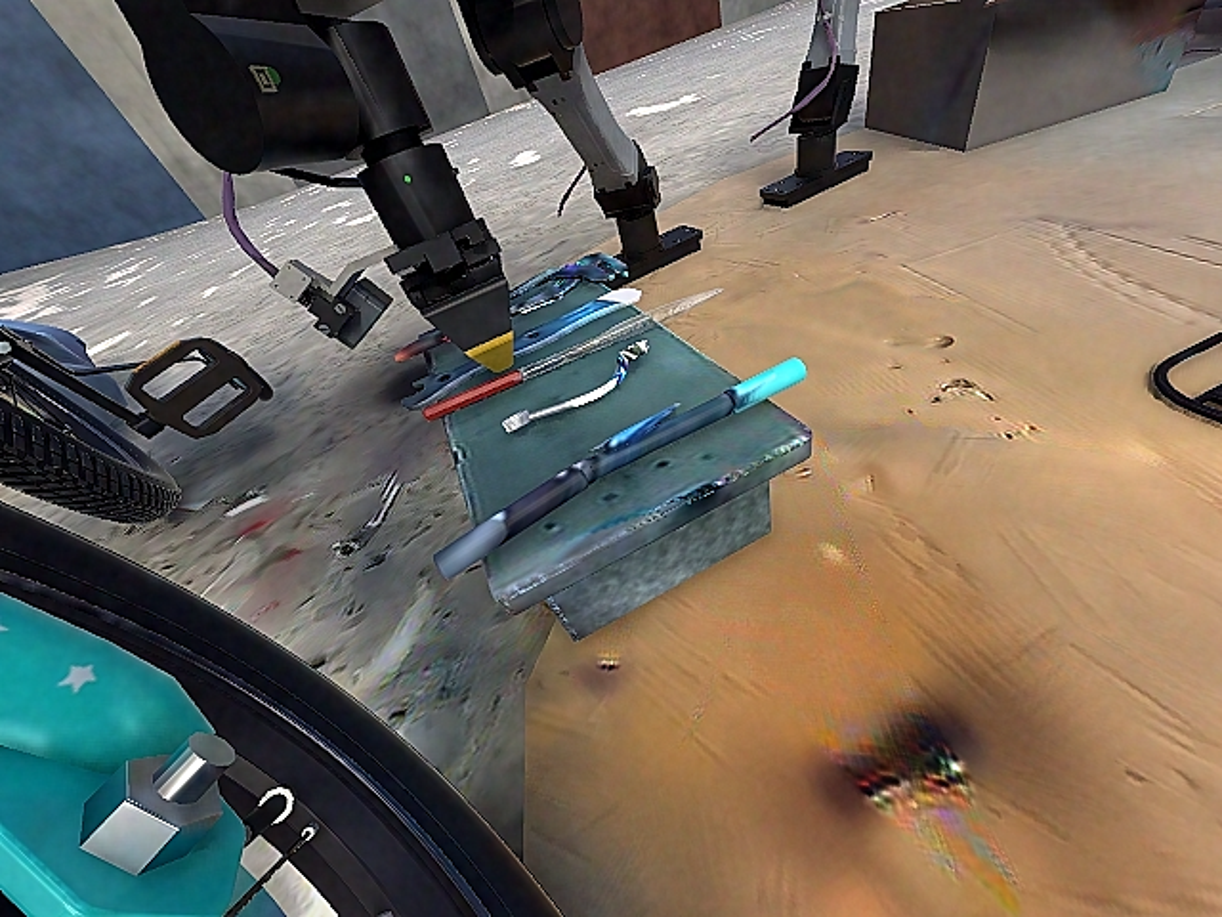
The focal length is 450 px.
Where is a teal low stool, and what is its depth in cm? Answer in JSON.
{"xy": [694, 497], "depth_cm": 23.5}
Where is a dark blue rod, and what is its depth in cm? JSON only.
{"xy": [552, 490], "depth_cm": 24.5}
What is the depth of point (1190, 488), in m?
0.28
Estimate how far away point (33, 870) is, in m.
0.06
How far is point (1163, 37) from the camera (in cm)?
67.1
